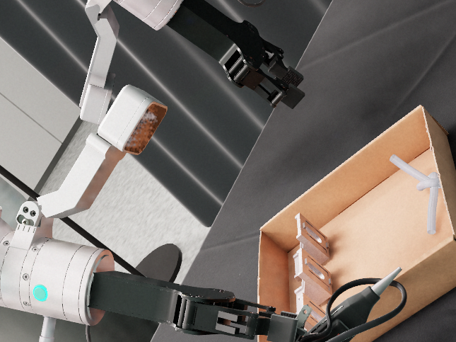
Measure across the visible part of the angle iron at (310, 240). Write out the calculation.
True size ~ 4.1 cm
Endpoints: (297, 228), (329, 256)
Size in pixels = sqrt((329 - 297)**2 + (256 - 228)**2) = 43 px
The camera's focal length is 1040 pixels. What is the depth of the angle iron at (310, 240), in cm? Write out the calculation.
Depth = focal length * true size / size in pixels = 1040 * 4.1 / 43 = 99.2 cm
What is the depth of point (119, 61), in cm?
251.8
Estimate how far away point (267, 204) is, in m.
1.131
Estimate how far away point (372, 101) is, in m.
1.093
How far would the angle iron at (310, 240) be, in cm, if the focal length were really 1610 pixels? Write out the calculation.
Depth = focal length * true size / size in pixels = 1610 * 4.1 / 43 = 153.5 cm
